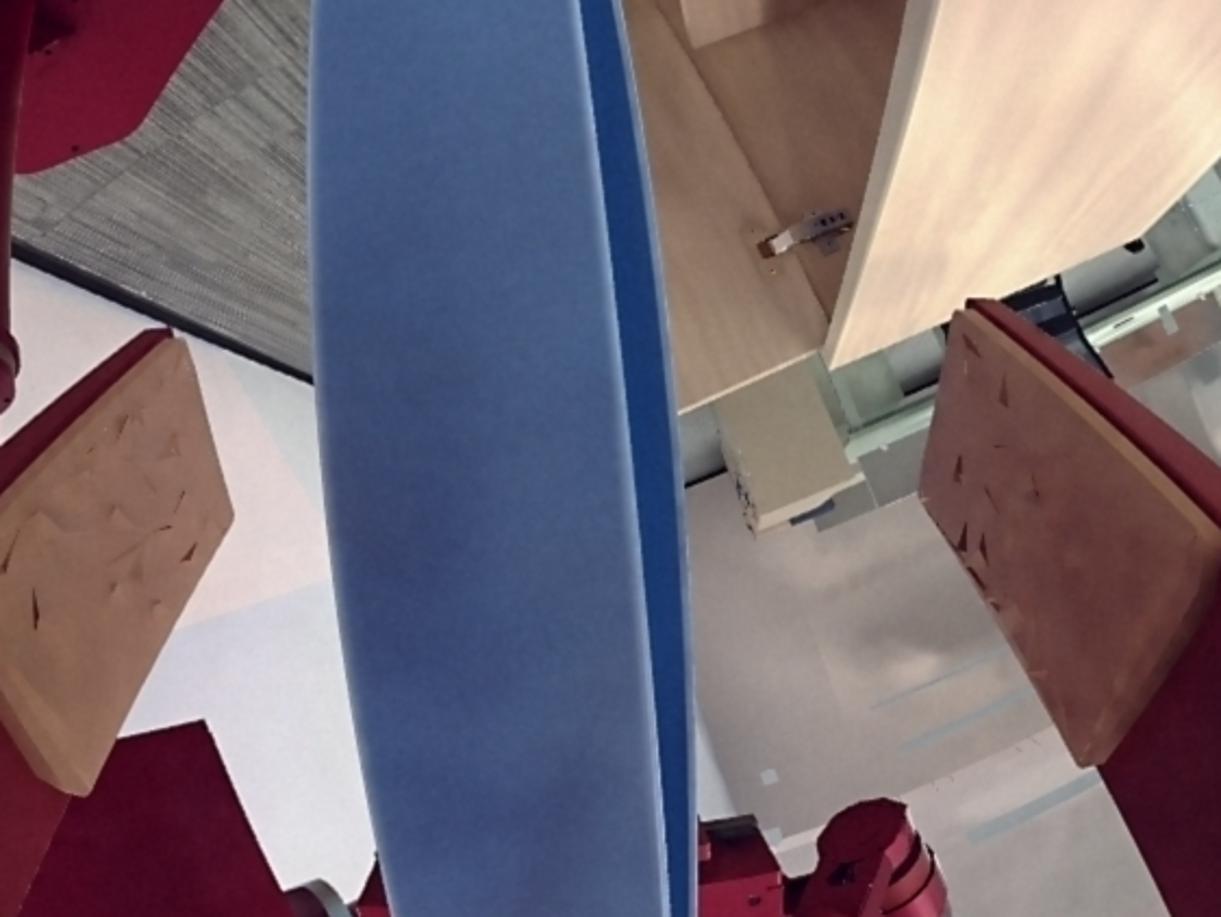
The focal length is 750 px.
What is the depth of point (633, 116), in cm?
8.8
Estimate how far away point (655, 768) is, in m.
0.08
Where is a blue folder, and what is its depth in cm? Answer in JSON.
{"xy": [492, 353], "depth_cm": 8.4}
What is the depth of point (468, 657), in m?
0.08
